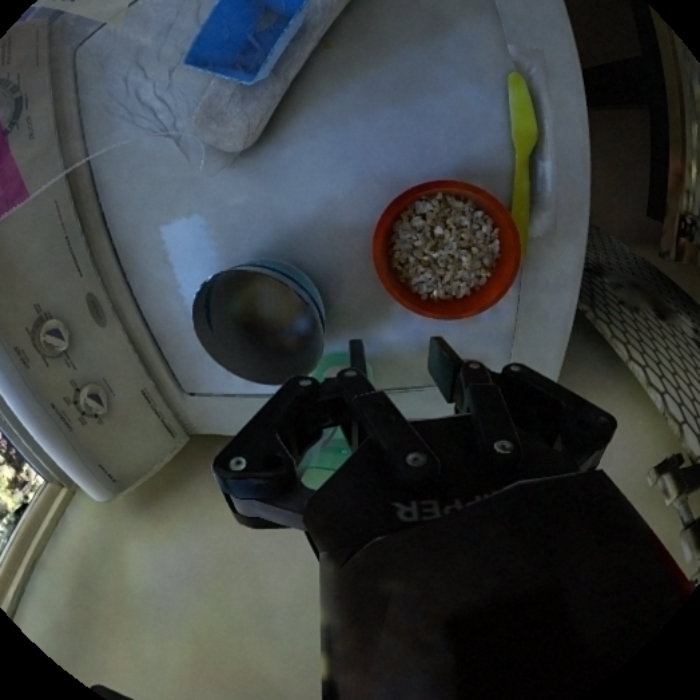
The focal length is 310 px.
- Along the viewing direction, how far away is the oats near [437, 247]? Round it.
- about 0.22 meters
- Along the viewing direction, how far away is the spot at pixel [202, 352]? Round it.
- about 0.34 meters
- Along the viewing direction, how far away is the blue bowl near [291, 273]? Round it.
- about 0.23 meters
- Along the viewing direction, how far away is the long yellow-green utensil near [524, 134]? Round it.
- about 0.18 meters
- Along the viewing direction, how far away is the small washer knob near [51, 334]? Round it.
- about 0.22 meters
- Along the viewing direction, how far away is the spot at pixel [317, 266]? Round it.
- about 0.26 meters
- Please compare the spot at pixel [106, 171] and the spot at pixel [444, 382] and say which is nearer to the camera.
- the spot at pixel [444, 382]
